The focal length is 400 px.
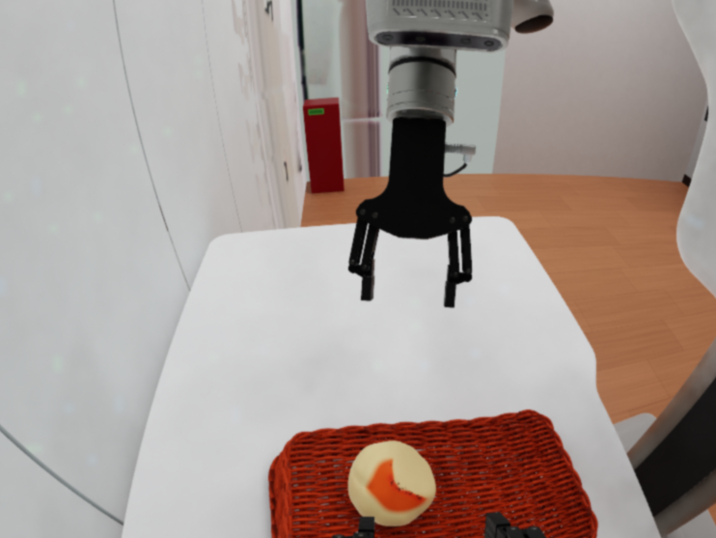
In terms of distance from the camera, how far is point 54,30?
0.810 feet

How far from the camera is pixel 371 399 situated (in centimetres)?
43.1

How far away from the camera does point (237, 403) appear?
0.432 meters

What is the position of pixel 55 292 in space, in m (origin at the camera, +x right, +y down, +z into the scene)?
(-0.271, 0.018, 0.282)

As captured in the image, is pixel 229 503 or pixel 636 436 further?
pixel 636 436

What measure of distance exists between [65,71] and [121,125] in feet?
0.398

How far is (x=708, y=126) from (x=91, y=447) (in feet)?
1.901

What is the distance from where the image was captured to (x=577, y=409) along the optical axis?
1.285 ft

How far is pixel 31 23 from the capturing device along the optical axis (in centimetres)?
21.3

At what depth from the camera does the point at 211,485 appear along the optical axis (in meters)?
0.348

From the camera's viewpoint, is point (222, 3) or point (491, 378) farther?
point (222, 3)

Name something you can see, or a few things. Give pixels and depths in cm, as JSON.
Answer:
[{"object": "round pastry", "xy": [381, 482], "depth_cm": 21.7}]

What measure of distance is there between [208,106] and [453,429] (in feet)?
2.383

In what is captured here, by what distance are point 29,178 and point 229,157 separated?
2.103ft

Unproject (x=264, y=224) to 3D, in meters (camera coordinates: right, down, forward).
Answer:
(-0.298, -0.142, 1.236)

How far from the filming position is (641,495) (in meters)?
0.291

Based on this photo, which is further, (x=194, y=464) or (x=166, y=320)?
(x=166, y=320)

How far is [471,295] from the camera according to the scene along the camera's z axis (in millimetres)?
561
